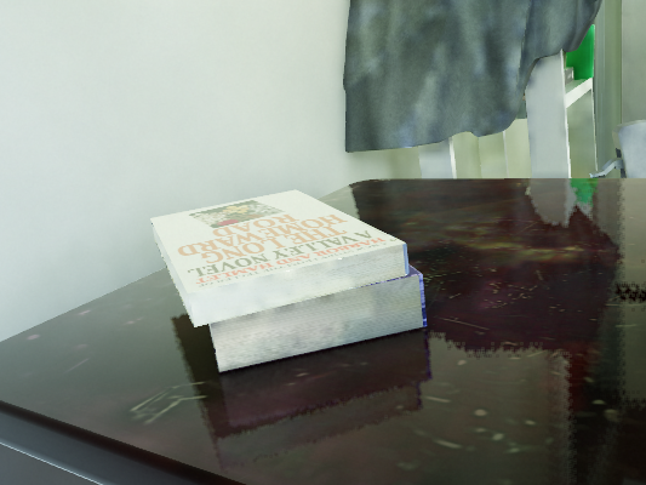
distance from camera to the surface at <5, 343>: 38.5 cm
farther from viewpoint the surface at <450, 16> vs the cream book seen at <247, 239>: the surface at <450, 16>
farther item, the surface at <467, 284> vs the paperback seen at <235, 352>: the surface at <467, 284>
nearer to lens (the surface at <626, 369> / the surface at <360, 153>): the surface at <626, 369>
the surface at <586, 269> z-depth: 38.3 cm
